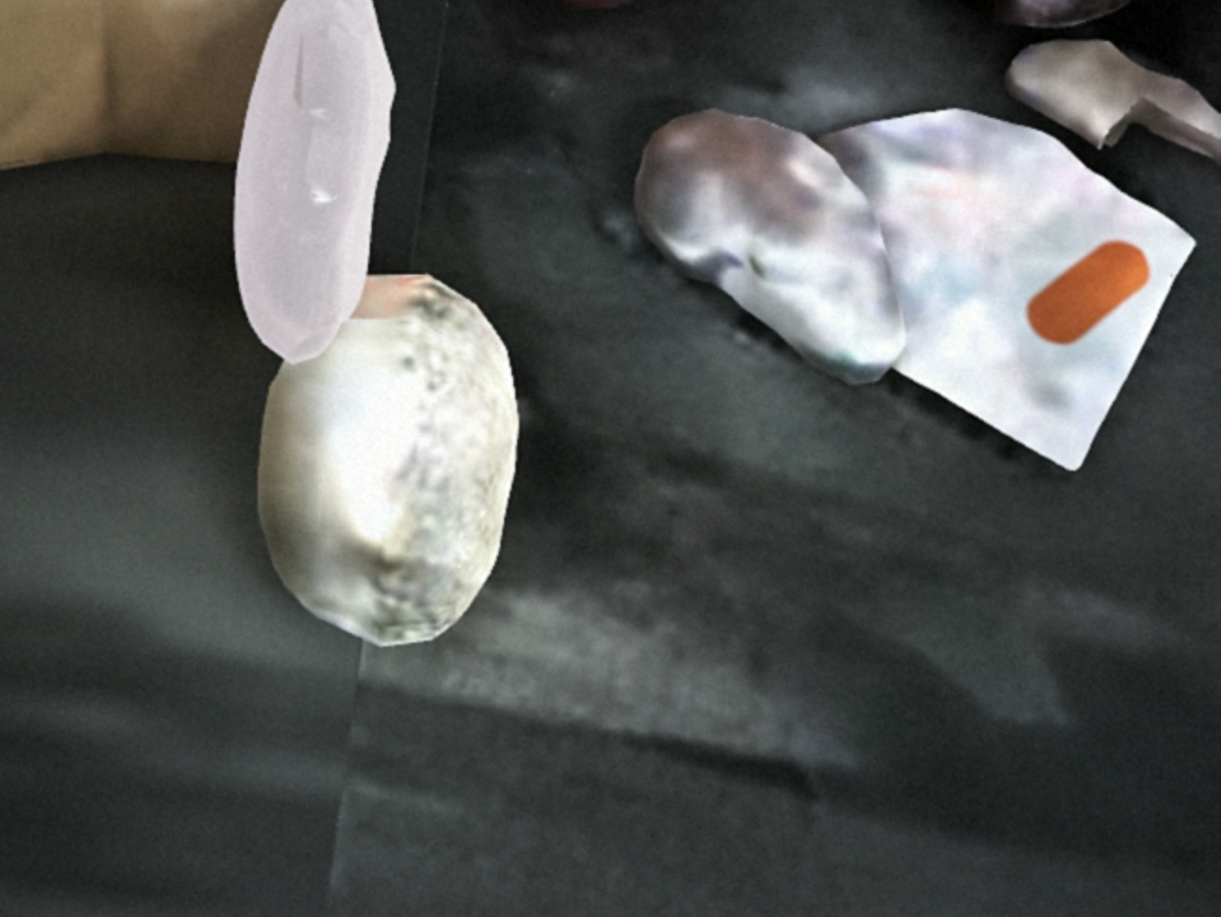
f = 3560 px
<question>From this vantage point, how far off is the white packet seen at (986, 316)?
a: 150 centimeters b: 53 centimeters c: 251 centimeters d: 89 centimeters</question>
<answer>d</answer>
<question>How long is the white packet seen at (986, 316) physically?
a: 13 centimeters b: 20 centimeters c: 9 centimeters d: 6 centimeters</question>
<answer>a</answer>
